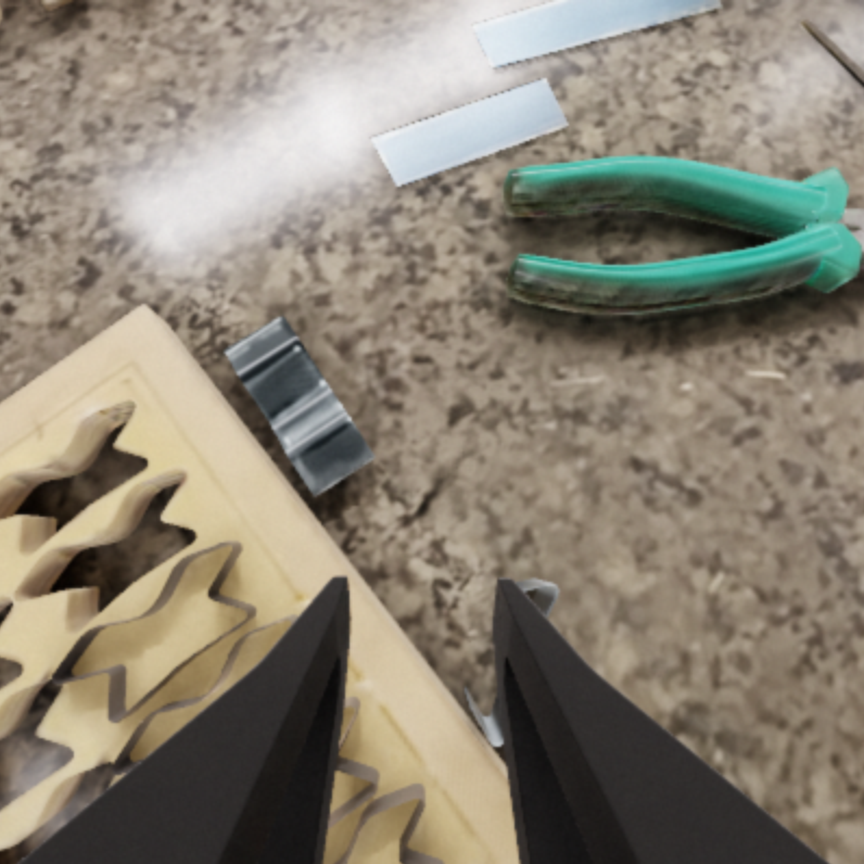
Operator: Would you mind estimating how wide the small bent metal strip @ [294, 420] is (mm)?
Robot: approximately 23mm
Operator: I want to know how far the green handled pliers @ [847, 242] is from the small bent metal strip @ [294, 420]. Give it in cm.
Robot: approximately 19.7cm
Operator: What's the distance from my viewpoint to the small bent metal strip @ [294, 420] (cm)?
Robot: approximately 18.1cm
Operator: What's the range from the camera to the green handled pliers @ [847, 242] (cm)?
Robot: approximately 18.2cm
